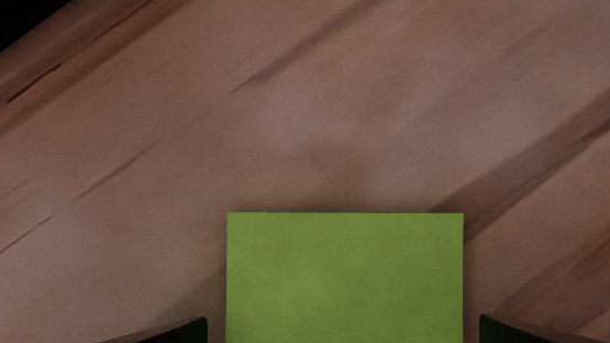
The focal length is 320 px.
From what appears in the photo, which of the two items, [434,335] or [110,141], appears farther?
[110,141]

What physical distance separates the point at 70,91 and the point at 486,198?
0.467 ft

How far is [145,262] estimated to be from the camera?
0.11 metres

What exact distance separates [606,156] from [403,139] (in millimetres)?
70

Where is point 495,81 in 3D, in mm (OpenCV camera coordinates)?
(65, -30, 103)

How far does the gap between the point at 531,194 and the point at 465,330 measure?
52 millimetres

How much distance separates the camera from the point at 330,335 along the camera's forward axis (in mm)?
97

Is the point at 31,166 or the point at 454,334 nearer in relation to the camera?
the point at 454,334

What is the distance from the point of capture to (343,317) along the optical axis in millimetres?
97

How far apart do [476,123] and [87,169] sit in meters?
0.13

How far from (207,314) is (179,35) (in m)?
0.09

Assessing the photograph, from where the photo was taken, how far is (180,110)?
4.46 inches

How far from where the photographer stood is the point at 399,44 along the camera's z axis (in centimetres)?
10.8

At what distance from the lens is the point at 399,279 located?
0.10m

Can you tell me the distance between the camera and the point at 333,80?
0.357 ft

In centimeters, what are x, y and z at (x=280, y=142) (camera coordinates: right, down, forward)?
(-0.7, -0.9, 10.9)

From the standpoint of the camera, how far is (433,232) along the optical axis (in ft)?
0.32

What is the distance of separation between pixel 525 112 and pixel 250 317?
113 mm

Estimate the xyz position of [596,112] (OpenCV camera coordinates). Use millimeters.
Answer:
(100, -20, 99)

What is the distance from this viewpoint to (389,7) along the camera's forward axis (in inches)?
4.29
